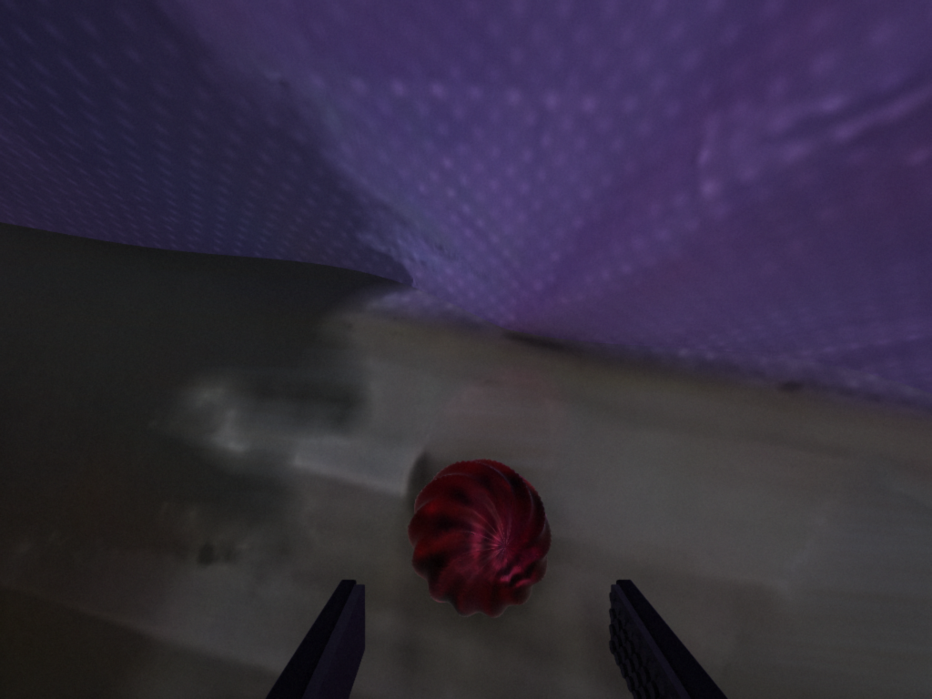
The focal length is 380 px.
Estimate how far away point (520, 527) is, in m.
0.14
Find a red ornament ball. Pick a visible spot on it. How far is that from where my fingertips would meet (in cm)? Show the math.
Where the fingertips would meet: at (484, 589), depth ~ 12.7 cm
Red ornament ball: at (472, 505), depth ~ 14.2 cm
Forward = object depth - fingertip depth = 14.2 - 12.7 = 1.5 cm
Right of the fingertips ~ -0.4 cm
Down from the fingertips ~ -2.2 cm
Total distance = sqrt(forward**2 + right**2 + down**2) = sqrt(1.5**2 + (-0.4)**2 + (-2.2)**2) = 2.7 cm
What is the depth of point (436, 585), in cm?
14.0
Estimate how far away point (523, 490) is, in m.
0.15
